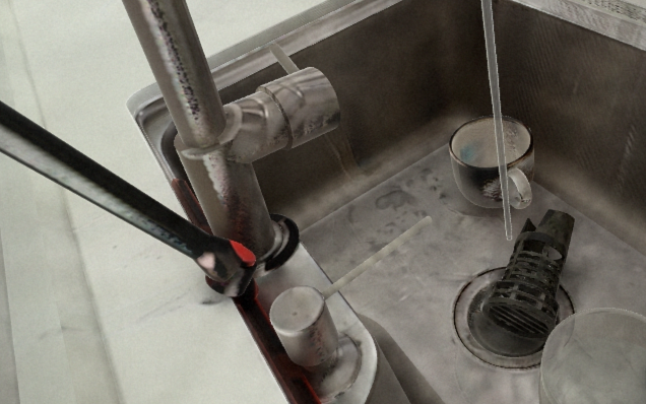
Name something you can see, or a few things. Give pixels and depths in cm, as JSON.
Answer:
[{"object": "steel tap", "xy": [260, 124], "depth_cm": 36.0}, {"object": "dark grey cage filter", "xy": [562, 230], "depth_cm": 53.8}]

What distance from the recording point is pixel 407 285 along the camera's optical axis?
1.998 feet

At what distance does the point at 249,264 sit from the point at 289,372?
0.068 meters

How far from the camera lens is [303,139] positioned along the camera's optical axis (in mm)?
381

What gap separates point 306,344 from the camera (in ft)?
0.996

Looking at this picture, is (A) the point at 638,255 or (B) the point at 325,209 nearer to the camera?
(A) the point at 638,255

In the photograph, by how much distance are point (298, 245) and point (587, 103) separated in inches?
13.72

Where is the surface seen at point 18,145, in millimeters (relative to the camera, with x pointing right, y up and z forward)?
(-136, 26, 275)

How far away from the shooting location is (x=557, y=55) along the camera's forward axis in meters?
0.565

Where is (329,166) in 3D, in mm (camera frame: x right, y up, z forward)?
(10, 45, 725)

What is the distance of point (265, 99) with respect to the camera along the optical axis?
36.7 cm

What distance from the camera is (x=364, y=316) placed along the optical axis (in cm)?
59.9

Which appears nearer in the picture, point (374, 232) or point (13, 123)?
point (13, 123)

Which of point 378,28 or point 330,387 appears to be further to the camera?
point 378,28

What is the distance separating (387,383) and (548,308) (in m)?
0.226

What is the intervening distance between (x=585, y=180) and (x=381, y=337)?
28.9 cm

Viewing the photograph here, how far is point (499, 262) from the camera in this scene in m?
0.594

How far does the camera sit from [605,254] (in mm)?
561
